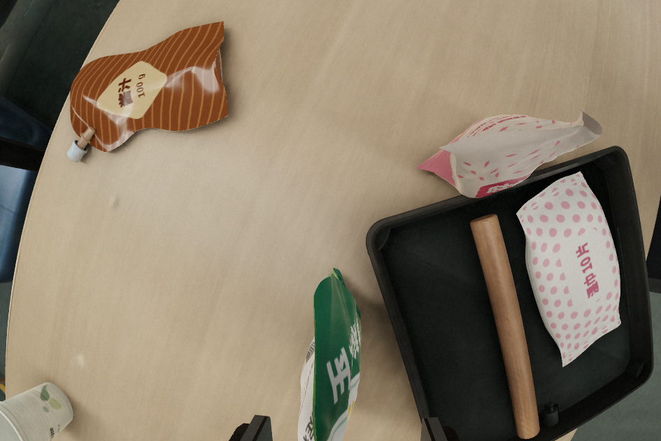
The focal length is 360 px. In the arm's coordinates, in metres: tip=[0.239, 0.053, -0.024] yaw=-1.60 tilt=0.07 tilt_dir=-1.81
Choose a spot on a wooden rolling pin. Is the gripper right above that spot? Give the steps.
Wooden rolling pin: at (513, 367)
Where the gripper would land: (345, 421)
Error right in the image: about 0.158 m
Error up in the image: about -0.035 m (as if seen from straight overhead; perspective puts the point's pixel above the landing spot)
Image right, in the arm's axes = (cos(yaw), sin(yaw)) = (cos(-1.60), sin(-1.60)) = (-0.029, -1.000)
Image up, in the arm's axes = (-sin(yaw), cos(yaw)) = (1.000, -0.029)
Move = error right * image right + error up * image up = 0.158 * (-0.029, -1.000) + (-0.035) * (1.000, -0.029) = (-0.040, -0.157) m
New position = tip + move = (0.239, 0.053) + (-0.040, -0.157) = (0.199, -0.104) m
Distance to move = sqrt((-0.040)^2 + (-0.157)^2) = 0.162 m
Lined up (within 0.02 m)? 0.162 >= 0.02, so no
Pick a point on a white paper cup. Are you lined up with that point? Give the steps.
White paper cup: at (40, 409)
Where the gripper would land: (345, 421)
Error right in the image: about -0.324 m
Error up in the image: about -0.114 m (as if seen from straight overhead; perspective puts the point's pixel above the landing spot)
Image right, in the arm's axes = (cos(yaw), sin(yaw)) = (cos(-1.60), sin(-1.60)) = (-0.029, -1.000)
Image up, in the arm's axes = (-sin(yaw), cos(yaw)) = (1.000, -0.029)
Move = error right * image right + error up * image up = -0.324 * (-0.029, -1.000) + (-0.114) * (1.000, -0.029) = (-0.105, 0.327) m
New position = tip + move = (0.239, 0.053) + (-0.105, 0.327) = (0.134, 0.380) m
Distance to move = sqrt((-0.105)^2 + 0.327^2) = 0.343 m
Lined up (within 0.02 m)? 0.343 >= 0.02, so no
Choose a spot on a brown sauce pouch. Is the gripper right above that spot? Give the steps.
Brown sauce pouch: at (192, 78)
Where the gripper would land: (345, 421)
Error right in the image: about -0.134 m
Error up in the image: about 0.225 m
Image right, in the arm's axes = (cos(yaw), sin(yaw)) = (cos(-1.60), sin(-1.60)) = (-0.029, -1.000)
Image up, in the arm's axes = (-sin(yaw), cos(yaw)) = (1.000, -0.029)
Move = error right * image right + error up * image up = -0.134 * (-0.029, -1.000) + 0.225 * (1.000, -0.029) = (0.229, 0.127) m
New position = tip + move = (0.239, 0.053) + (0.229, 0.127) = (0.468, 0.180) m
Distance to move = sqrt(0.229^2 + 0.127^2) = 0.262 m
Lined up (within 0.02 m)? 0.262 >= 0.02, so no
